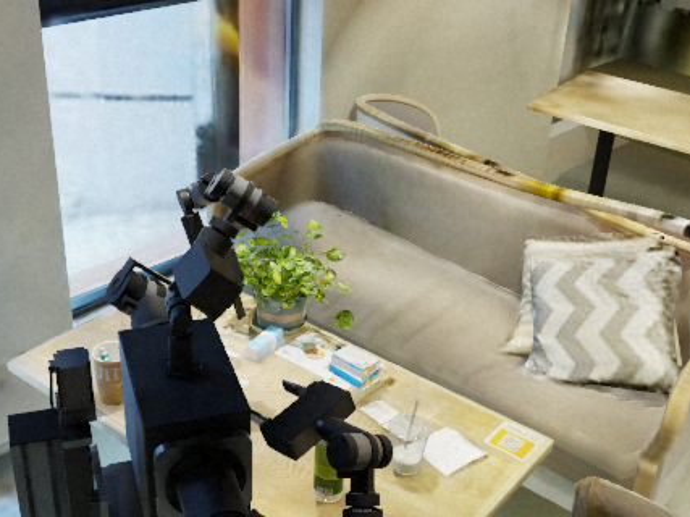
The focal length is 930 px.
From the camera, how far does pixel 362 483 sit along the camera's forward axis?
1.528 metres

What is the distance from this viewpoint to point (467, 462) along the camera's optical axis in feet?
6.656

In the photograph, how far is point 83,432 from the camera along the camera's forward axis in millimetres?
1509

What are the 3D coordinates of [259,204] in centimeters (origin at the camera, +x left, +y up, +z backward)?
(18.1, 11.5, -197.1)

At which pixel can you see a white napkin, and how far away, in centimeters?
[458,446], 207.9 centimeters

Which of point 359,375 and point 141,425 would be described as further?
point 359,375

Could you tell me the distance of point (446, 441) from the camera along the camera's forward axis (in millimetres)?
2092

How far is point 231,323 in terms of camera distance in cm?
245.5

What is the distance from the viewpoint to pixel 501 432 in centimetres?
213.8

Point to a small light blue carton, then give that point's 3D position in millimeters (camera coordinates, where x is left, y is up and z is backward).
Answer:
(252,351), at (230, -232, -2320)

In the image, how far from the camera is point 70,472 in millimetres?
1516

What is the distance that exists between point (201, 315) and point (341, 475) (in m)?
1.046

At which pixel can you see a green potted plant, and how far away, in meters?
(288,314), 2.417 meters

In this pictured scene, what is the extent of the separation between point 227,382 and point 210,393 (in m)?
0.040

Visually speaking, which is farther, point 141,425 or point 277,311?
point 277,311

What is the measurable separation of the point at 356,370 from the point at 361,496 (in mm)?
665

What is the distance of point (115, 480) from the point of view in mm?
1682

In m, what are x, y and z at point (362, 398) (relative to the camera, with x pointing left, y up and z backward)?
(-0.042, -0.332, -2.217)

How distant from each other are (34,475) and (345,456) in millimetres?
516

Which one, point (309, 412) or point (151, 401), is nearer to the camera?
point (151, 401)

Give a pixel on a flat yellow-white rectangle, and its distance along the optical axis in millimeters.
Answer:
(511,437), 2125 millimeters

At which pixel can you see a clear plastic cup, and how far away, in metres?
(404, 459), 1.966 metres
